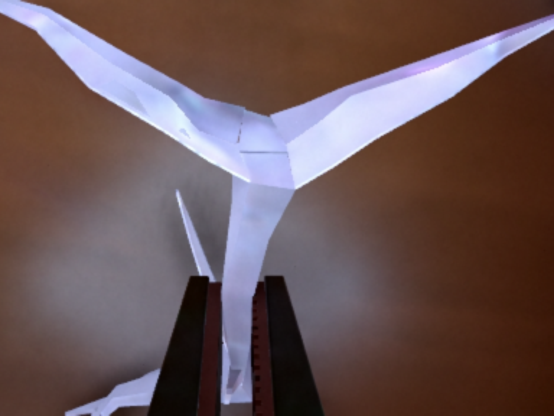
sensor-to-point (251,163) distance (meters) = 0.17
the lavender crane @ (267,168) range from camera (meters) = 0.17
point (162,101) depth (meters) = 0.17
depth order point (297,120) vs point (270,2) - farther = point (270,2)
